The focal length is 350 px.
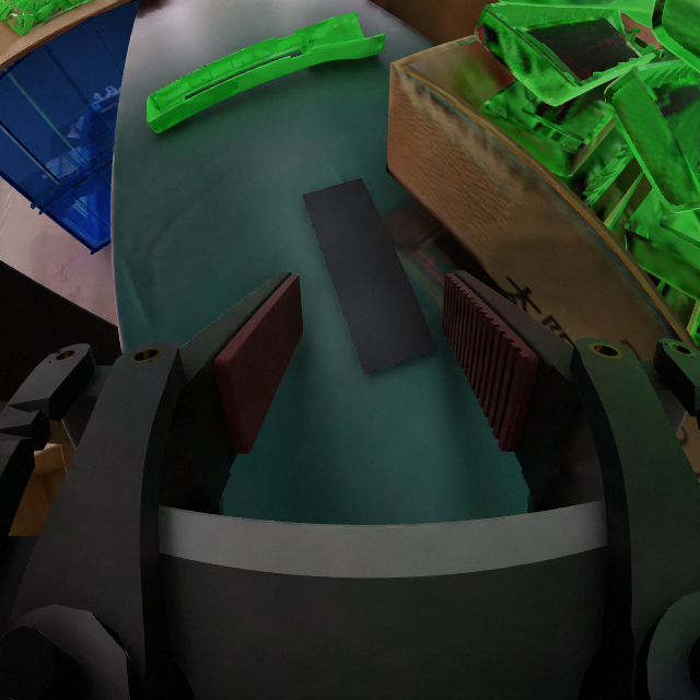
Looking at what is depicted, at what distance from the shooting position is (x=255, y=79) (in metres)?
0.178

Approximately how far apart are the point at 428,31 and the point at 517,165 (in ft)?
0.778

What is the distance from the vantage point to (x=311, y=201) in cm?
16.0

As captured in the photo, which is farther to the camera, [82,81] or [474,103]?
[82,81]

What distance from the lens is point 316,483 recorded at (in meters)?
0.132

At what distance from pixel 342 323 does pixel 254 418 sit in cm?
8.2

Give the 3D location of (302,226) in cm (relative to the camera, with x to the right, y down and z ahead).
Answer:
(-2.3, -5.9, 16.1)

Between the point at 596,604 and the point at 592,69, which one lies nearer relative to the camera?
the point at 596,604

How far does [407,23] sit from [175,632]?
360mm

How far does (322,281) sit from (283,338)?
6.1 centimetres

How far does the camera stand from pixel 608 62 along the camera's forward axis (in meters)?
0.088

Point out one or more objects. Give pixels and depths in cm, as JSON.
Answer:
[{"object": "black panel", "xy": [374, 325], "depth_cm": 14.3}, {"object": "green housing", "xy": [322, 38], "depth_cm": 19.2}]

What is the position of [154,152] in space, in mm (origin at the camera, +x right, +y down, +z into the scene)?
(-129, -131, 185)

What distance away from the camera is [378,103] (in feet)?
0.599

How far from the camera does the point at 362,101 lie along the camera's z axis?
0.603ft

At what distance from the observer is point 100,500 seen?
0.071ft

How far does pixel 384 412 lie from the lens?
138 millimetres

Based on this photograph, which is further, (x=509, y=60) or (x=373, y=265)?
(x=373, y=265)
